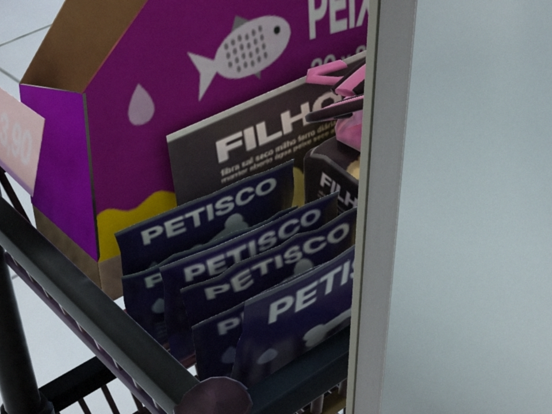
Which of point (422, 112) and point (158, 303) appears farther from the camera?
point (158, 303)

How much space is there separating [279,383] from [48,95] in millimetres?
225

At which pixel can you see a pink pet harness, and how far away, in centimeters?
(350, 126), 60.0 centimeters

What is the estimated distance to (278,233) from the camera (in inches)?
22.02

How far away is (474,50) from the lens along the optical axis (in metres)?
0.29

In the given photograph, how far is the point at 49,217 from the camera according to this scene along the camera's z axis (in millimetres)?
616

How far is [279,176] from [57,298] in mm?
148

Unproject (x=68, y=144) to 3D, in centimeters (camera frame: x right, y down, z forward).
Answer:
(-11.7, -3.5, 57.0)

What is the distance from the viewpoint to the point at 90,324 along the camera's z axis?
20.04 inches

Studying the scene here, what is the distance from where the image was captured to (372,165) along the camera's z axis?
0.34 m

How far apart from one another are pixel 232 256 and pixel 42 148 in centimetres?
14.1

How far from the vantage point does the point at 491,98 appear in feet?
0.97

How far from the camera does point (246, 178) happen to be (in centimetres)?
58.1

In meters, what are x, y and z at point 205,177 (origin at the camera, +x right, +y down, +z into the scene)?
(-0.042, -0.018, 0.602)

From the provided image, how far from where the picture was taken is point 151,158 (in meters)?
0.59

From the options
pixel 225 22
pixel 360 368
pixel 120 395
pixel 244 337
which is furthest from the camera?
pixel 120 395

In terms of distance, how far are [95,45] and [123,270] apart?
0.534 feet

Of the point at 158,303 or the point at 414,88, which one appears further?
the point at 158,303
